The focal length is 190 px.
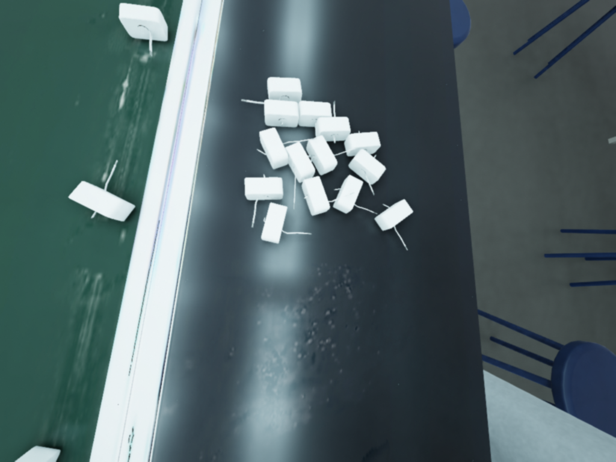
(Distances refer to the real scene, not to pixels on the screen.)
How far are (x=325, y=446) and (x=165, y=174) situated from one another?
316mm

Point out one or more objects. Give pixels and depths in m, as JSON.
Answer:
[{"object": "white block", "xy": [269, 225], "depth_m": 0.190}, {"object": "white belt rail", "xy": [163, 280], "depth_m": 0.182}]

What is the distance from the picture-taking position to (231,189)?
0.209 meters

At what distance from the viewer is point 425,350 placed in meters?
0.219

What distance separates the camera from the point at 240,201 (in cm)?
20.9

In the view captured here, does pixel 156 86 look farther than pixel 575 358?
No

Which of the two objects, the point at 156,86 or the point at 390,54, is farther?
the point at 390,54

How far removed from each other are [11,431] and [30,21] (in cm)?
38.6

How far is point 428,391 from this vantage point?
21.2 centimetres

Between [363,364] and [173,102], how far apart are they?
1.162 ft

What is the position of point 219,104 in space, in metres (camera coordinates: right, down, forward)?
(-0.103, -0.148, 0.223)

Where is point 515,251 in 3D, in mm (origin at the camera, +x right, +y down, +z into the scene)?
(1320, 132, 1212)

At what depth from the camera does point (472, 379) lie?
0.733 feet

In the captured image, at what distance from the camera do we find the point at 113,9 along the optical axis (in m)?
0.218

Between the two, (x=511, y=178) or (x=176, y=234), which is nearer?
(x=176, y=234)

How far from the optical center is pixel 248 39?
243 mm

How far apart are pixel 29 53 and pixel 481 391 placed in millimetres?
614

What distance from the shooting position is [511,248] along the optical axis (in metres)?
1.210
